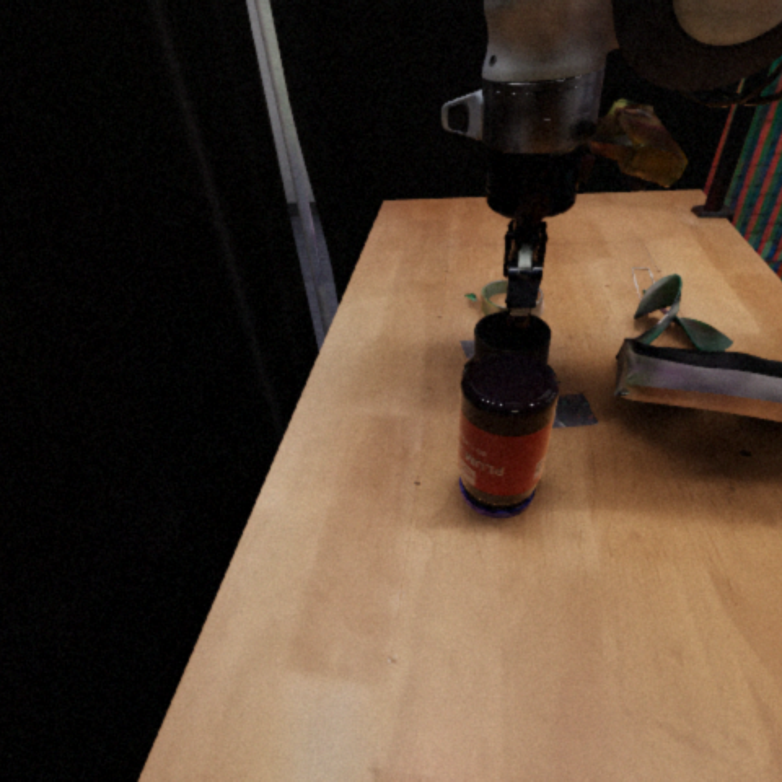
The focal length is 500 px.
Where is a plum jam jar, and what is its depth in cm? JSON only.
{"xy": [510, 440], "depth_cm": 36.6}
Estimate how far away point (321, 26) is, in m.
0.934
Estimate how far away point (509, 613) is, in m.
0.372
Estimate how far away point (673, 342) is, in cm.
59.5
